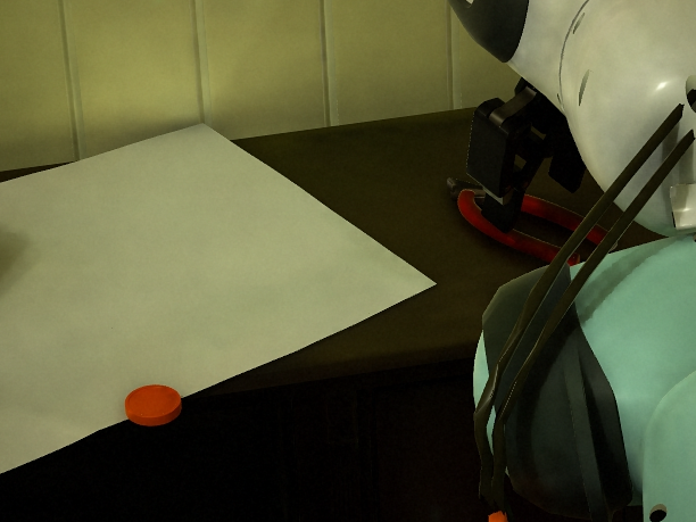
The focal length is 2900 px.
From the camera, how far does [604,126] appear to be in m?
1.17

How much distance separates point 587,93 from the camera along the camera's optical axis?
3.917 ft

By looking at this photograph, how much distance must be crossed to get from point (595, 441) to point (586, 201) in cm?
69.1

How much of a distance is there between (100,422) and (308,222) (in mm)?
231

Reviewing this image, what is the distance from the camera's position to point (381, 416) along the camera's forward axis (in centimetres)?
170.1

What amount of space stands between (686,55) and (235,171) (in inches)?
28.20

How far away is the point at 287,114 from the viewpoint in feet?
6.26

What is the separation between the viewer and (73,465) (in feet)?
5.89

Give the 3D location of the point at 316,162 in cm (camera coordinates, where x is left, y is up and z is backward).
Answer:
(2.0, 6.3, -185.5)

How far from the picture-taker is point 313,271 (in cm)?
174.3

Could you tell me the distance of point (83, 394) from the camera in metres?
1.65

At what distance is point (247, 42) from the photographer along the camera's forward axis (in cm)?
187.5

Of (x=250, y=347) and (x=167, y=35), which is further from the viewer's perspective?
(x=167, y=35)

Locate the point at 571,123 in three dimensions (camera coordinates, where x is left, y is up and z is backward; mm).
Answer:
(-95, 58, -1229)

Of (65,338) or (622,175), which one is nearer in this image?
(622,175)

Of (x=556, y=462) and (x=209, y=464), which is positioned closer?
(x=556, y=462)

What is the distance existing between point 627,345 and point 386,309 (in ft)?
1.95
